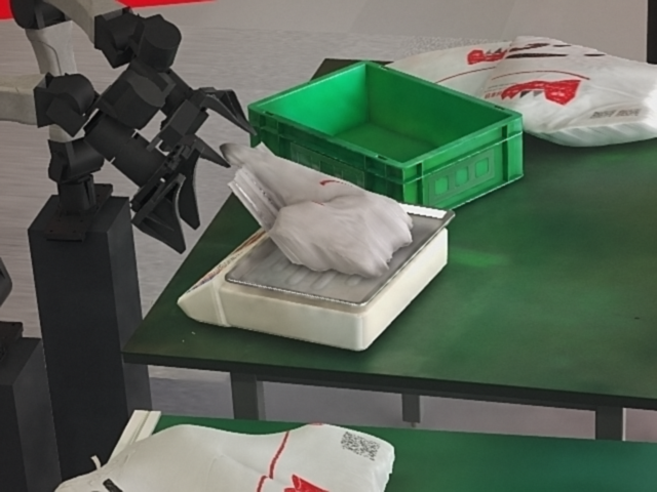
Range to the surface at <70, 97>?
Around 2.64 meters.

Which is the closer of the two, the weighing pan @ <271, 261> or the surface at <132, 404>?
The weighing pan @ <271, 261>.

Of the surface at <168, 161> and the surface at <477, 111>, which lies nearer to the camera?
The surface at <168, 161>.

